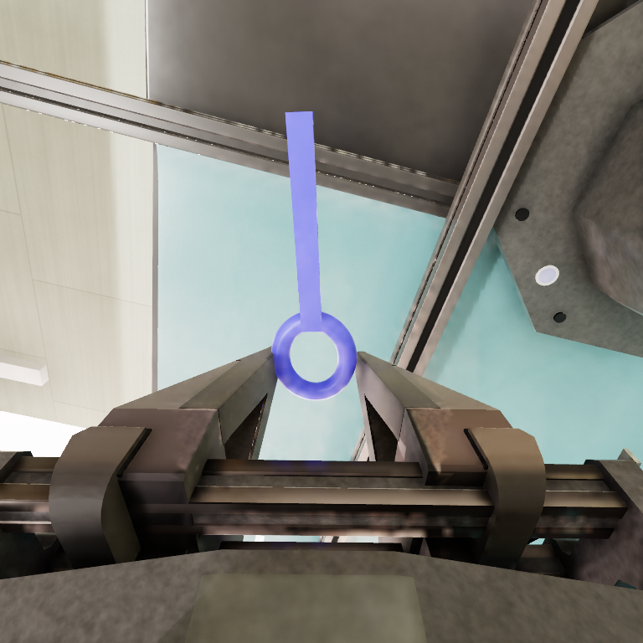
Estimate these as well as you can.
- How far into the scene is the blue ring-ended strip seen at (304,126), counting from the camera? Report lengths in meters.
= 0.110
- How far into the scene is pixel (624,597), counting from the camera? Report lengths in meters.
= 0.056
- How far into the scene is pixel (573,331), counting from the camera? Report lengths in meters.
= 0.243
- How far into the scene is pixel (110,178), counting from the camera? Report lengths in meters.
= 0.956
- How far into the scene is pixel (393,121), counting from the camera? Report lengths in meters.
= 0.215
